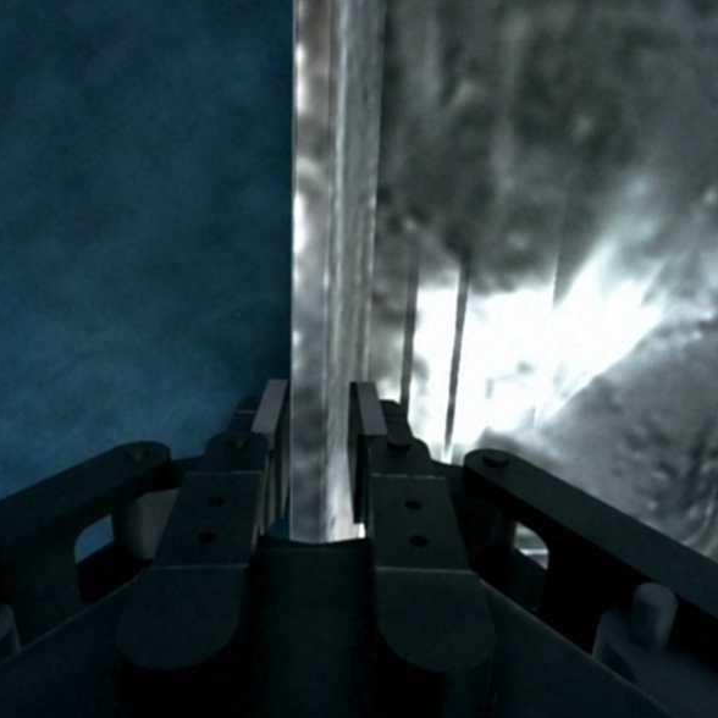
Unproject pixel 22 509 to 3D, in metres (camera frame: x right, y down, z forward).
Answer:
(-0.052, 0.023, 0.089)

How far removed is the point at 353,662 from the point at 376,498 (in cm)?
2.6

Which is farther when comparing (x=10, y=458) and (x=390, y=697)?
(x=10, y=458)

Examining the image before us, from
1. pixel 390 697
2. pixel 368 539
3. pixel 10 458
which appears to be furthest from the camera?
pixel 10 458

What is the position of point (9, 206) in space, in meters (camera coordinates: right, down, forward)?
(-0.097, -0.042, 0.160)

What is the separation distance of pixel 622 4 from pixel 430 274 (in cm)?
7.8

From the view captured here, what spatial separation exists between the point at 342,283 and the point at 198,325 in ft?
0.174

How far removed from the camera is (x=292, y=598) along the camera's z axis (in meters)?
0.075

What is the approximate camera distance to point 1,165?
157 mm

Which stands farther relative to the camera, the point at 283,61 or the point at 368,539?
the point at 283,61

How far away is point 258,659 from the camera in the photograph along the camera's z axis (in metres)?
0.065

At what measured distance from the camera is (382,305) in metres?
0.158

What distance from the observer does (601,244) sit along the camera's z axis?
162 millimetres

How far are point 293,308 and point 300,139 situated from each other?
37mm

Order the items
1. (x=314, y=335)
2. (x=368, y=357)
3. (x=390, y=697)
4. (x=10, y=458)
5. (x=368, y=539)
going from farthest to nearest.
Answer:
(x=10, y=458), (x=368, y=357), (x=314, y=335), (x=368, y=539), (x=390, y=697)

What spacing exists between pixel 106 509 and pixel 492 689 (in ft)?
0.219

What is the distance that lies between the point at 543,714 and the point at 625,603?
31 millimetres

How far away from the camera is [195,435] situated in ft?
0.602

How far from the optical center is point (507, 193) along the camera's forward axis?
0.154 m

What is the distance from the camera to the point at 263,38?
0.152m

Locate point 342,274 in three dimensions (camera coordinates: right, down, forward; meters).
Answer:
(-0.004, -0.021, 0.144)

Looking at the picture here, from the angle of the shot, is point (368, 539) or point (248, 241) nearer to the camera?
point (368, 539)

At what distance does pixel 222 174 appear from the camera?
0.527ft
